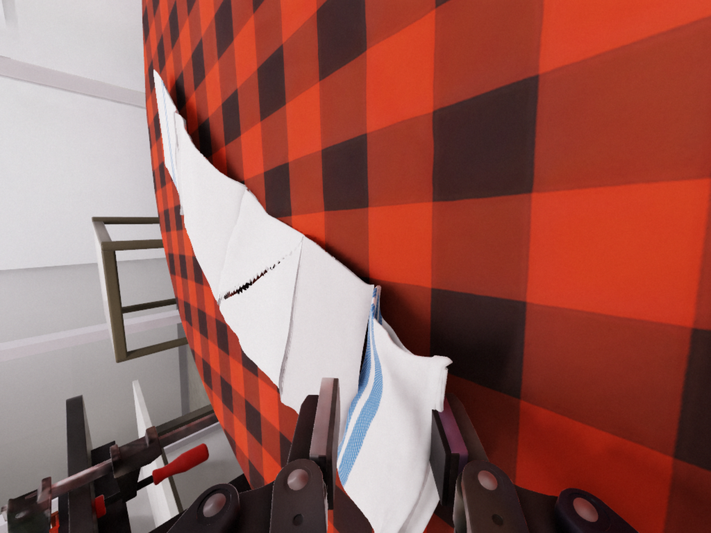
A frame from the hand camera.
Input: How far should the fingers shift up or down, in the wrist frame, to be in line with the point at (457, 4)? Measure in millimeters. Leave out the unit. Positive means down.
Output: -151
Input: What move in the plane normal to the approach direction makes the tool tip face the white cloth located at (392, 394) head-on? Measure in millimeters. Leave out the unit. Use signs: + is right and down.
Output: +9, +18
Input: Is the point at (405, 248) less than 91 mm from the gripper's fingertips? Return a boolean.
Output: True
